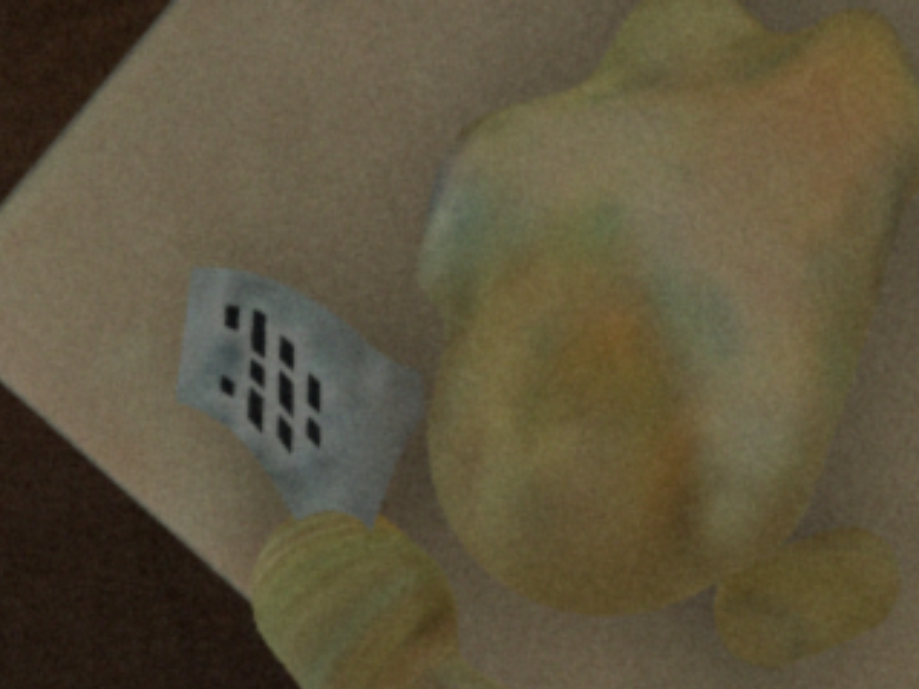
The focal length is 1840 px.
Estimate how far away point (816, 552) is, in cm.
14.0
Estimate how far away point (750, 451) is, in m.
0.119
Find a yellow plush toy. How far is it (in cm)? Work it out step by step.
Location: (713, 154)
Edges: (418, 281), (863, 345)
Size in pixels = √((863 - 418)² + (345 - 281)²) = 450 px
Actual size ≈ 3.0 cm
Distance from the camera = focal length × actual size / size in pixels = 1840 × 3.0 / 450 = 12.3 cm
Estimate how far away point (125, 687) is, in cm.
28.2
